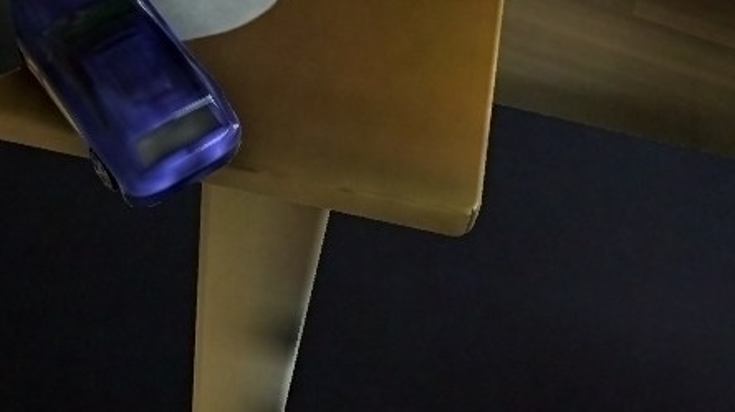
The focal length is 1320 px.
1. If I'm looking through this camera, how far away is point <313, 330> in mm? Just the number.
891
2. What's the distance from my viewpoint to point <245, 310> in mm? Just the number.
427
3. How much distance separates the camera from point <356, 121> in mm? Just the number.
319
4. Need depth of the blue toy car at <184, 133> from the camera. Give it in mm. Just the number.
291
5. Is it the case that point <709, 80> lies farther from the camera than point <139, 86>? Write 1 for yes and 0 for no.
1
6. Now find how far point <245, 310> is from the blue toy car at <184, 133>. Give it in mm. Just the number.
145
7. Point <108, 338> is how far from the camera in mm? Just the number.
863
